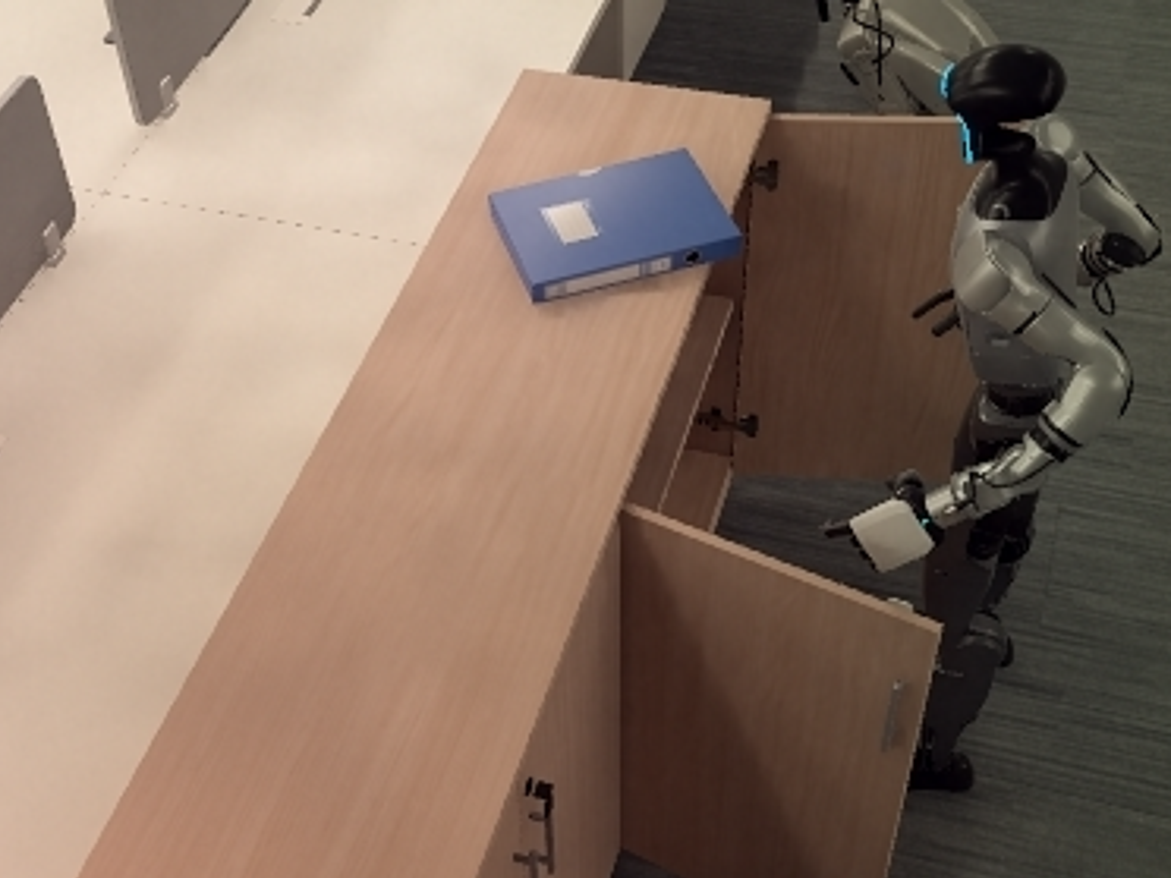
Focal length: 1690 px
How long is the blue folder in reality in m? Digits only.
0.33
